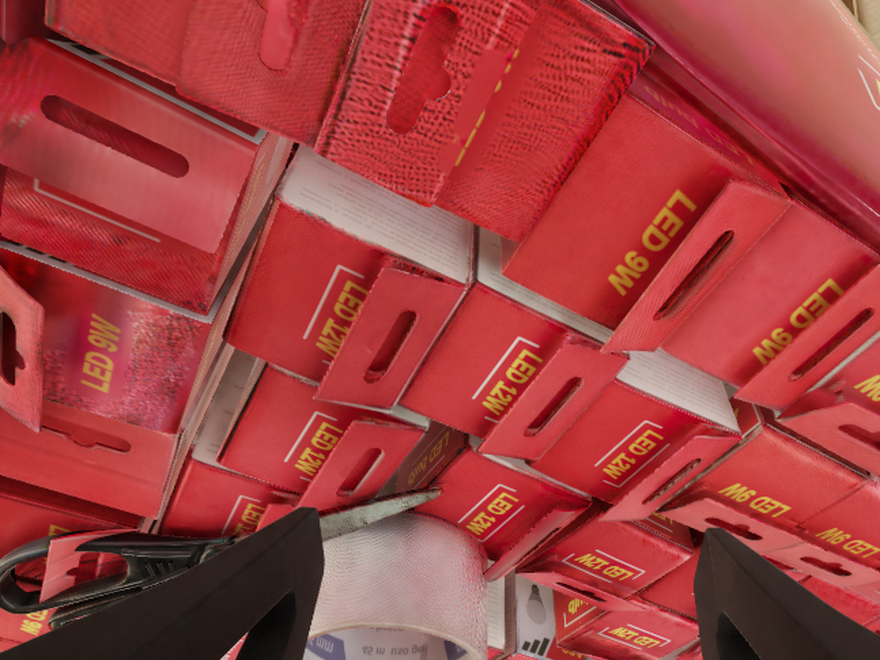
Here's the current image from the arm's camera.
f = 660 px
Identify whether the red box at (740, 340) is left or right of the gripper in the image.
The red box at (740, 340) is positioned to the gripper's right.
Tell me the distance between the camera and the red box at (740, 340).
Seen from the camera, the red box at (740, 340) lies at a depth of 20.7 cm.
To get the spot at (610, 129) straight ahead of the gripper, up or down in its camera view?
Pointing the TCP at the spot at (610, 129) means moving it in the image up.
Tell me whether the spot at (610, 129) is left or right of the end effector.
From the hand's current position, the spot at (610, 129) is to the right.
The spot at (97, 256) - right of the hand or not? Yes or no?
No
